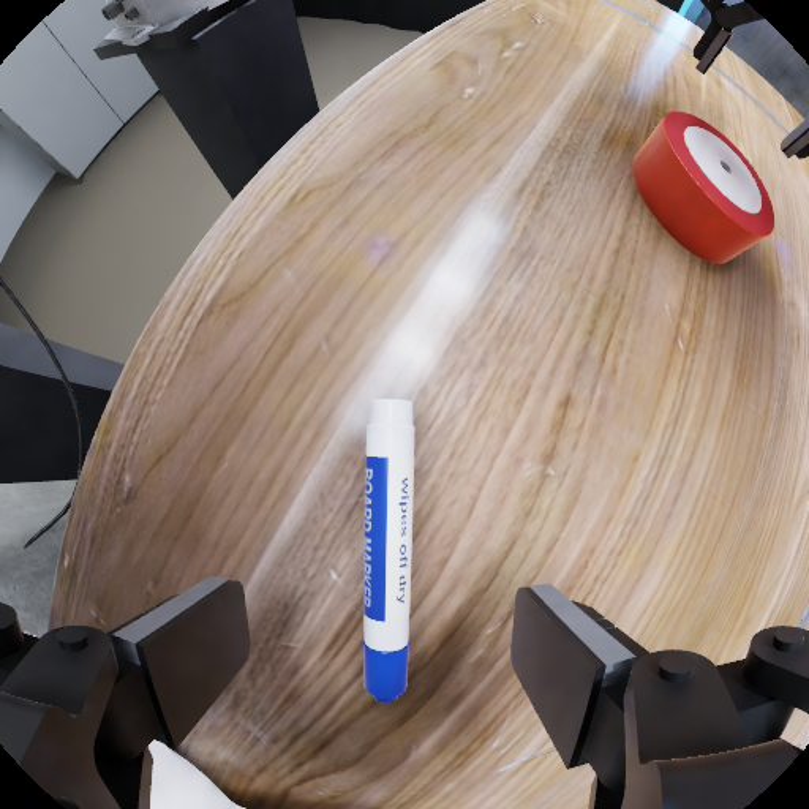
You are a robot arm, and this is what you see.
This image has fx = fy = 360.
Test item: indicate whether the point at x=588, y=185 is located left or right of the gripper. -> Right for the point at x=588, y=185.
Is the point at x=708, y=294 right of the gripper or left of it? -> Right, judging by the image.
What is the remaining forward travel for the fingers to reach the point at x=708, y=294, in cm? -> Around 6.0cm forward.
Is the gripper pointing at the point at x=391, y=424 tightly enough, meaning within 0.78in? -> no
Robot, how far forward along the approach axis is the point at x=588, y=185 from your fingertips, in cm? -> Something like 6.0cm.
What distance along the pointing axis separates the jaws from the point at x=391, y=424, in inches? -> 1.8in along the approach axis.
